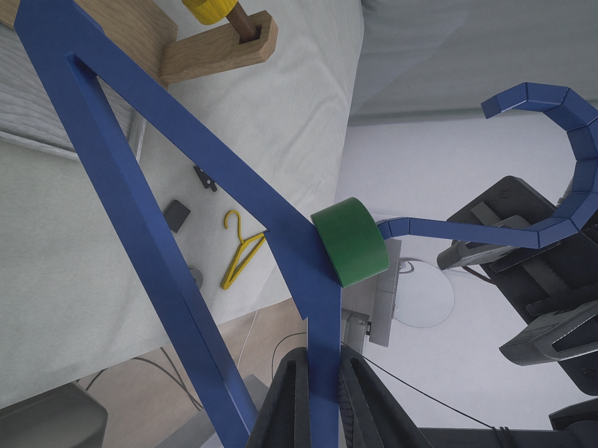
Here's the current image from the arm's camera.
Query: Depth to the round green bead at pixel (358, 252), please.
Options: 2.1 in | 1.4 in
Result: 2.1 in
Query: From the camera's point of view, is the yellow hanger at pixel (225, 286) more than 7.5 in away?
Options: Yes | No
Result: Yes
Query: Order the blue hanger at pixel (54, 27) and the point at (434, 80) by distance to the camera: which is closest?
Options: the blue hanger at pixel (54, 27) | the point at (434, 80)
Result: the blue hanger at pixel (54, 27)
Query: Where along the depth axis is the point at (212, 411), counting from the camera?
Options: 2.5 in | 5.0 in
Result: 2.5 in
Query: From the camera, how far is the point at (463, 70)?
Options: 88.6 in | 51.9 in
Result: 51.9 in
